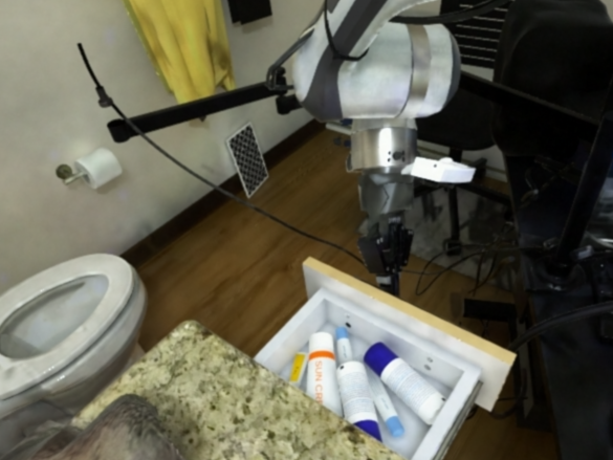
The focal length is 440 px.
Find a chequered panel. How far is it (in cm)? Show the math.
Position in the image: (254, 177)
Opposite edges: (238, 131), (258, 186)
Span in pixels = sqrt((258 - 238)^2 + (186 - 131)^2) = 59 px
True span ≈ 27.3 cm
Distance from the camera = focal length * true span / span in pixels = 440 * 27.3 / 59 = 203.6 cm
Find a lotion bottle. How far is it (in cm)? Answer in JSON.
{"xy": [398, 375], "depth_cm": 55.3}
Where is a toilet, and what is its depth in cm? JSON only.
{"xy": [18, 375], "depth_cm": 98.3}
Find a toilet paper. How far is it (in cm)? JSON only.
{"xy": [105, 162], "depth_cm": 142.3}
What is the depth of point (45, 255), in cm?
149.6
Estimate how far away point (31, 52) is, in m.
1.234
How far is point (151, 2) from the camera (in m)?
1.346
